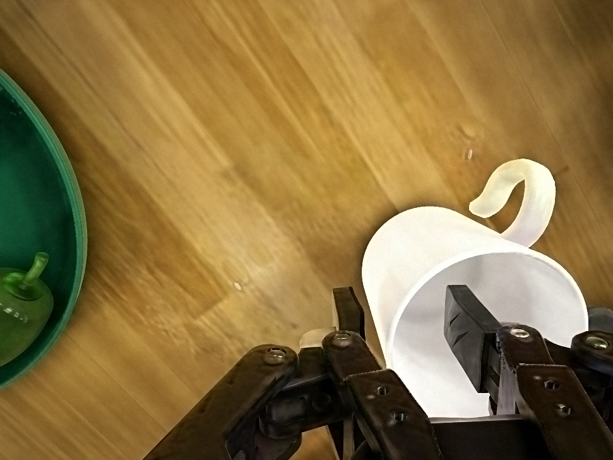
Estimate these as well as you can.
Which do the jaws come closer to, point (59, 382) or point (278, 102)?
point (278, 102)
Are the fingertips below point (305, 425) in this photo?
No.
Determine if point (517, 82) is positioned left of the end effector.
No.
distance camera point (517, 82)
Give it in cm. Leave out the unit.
21.5
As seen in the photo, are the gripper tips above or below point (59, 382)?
Above.
